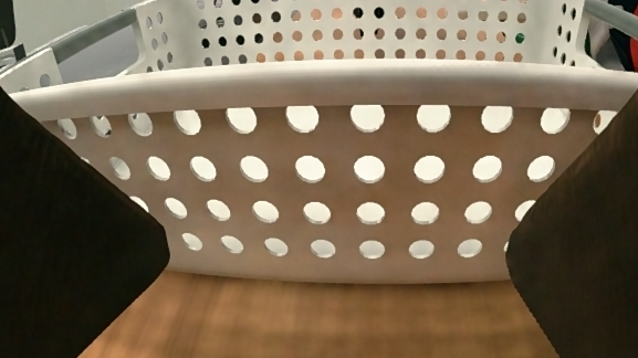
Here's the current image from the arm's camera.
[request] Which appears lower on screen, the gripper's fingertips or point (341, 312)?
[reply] point (341, 312)
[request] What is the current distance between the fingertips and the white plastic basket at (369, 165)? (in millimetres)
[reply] 97 millimetres
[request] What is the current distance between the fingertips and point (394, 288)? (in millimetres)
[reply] 51 millimetres
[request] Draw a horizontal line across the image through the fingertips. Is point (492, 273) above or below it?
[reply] below
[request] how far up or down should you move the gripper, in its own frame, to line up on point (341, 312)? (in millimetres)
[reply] 41 millimetres down
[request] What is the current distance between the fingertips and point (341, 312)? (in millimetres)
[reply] 46 millimetres
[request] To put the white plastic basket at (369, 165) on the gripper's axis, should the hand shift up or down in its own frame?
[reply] down
